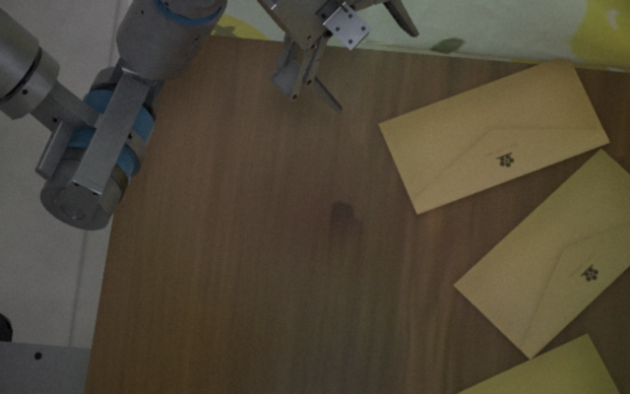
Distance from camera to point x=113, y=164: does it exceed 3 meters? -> no
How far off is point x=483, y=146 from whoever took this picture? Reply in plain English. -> 2.06 meters from the camera.
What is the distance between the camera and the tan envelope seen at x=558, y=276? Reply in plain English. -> Its depth is about 2.01 meters.
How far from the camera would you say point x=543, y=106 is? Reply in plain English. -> Close to 2.07 meters.
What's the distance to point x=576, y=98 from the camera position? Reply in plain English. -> 2.08 meters.
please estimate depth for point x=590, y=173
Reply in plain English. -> 2.05 meters or so.
